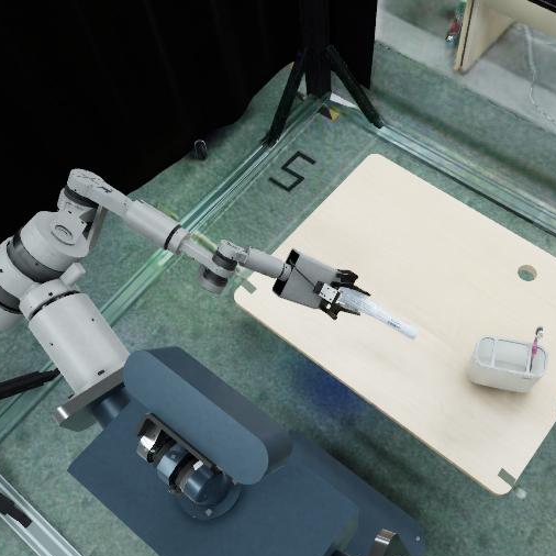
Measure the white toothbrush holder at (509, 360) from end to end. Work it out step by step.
True size ≈ 15.9 cm
Opposite edges: (471, 356), (546, 371)
Size in pixels = √((546 - 471)² + (371 - 356)²) = 76 px
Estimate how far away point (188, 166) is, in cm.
235.4
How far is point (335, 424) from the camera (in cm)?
188.6
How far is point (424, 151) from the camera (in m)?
2.332
